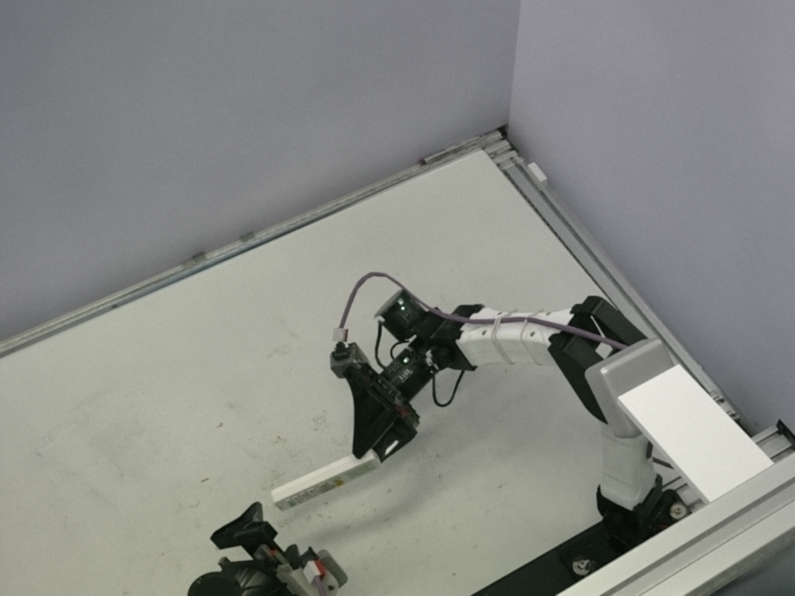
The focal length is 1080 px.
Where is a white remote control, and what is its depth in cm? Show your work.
Location: (292, 496)
Opposite edges: (272, 503), (377, 456)
Apparent size = sqrt((377 - 272)^2 + (503 - 456)^2) = 115 px
Actual size ≈ 15.3 cm
Distance = focal length * actual size / apparent size = 1080 * 15.3 / 115 = 143.7 cm
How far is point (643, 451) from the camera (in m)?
1.329
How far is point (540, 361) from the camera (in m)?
1.299
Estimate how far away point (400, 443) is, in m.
1.473
